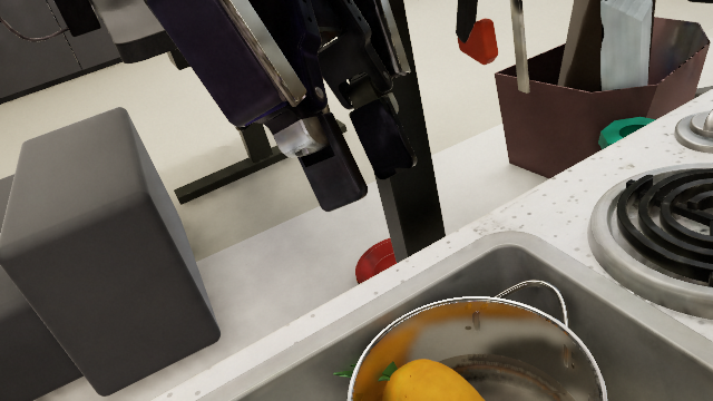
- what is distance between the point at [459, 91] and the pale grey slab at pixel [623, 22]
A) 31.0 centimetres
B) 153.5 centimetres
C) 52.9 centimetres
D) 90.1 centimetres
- D
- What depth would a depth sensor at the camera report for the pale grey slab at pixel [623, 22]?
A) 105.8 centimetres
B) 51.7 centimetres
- A
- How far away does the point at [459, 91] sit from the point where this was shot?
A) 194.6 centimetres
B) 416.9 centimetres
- A
